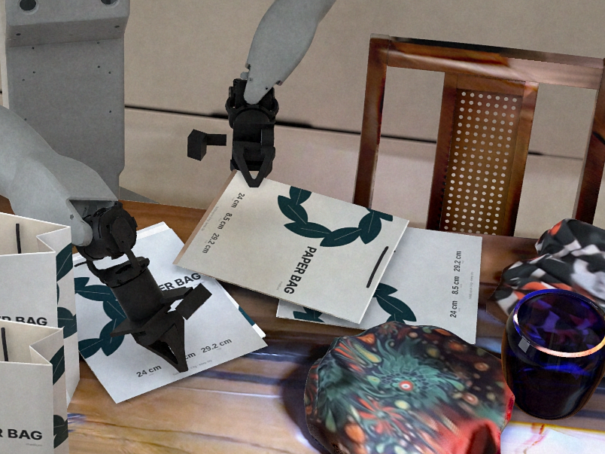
- From the wooden chair near (478, 65), how far is point (156, 113)?
- 1.27 m.
- The flat white paper bag near (342, 263) and the blue glass container near (540, 364): distance?
- 0.39 m.
- does the blue glass container near (540, 364) sit further than 4 m away from the lens
(Y/N)
- N.
- From where this photo was taken, how far away is the wooden chair near (478, 65)?
- 2.43 m.
